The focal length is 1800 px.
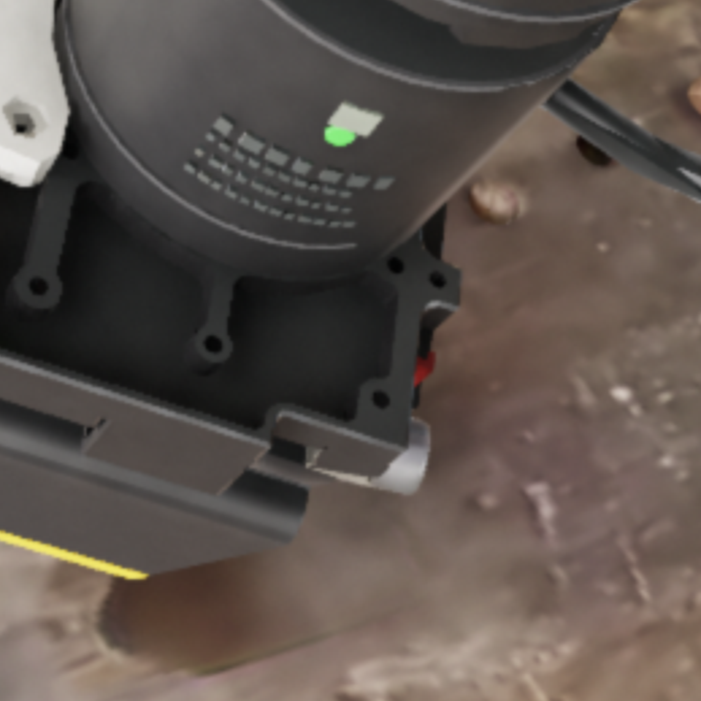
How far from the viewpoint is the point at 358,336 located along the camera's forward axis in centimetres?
23.3

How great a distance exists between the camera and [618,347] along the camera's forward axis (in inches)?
14.59

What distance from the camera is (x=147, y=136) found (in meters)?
0.21

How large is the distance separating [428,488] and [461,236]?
0.189 ft

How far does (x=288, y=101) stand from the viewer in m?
0.20

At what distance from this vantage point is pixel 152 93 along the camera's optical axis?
206mm

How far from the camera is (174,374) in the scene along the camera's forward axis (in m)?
0.22

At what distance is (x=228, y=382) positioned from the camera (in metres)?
0.22

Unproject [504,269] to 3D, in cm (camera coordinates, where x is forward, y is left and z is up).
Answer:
(37.2, -3.1, 1.7)

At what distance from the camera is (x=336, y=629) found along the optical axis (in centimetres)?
32.4

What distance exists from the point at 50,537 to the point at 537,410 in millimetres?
121

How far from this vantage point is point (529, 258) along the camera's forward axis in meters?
0.38

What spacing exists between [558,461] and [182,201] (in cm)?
15.7

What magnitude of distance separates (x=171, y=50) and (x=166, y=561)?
0.10 metres

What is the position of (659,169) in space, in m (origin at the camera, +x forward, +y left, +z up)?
(0.220, -0.037, 0.022)

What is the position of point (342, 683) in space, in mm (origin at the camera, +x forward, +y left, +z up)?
(320, 2, -58)
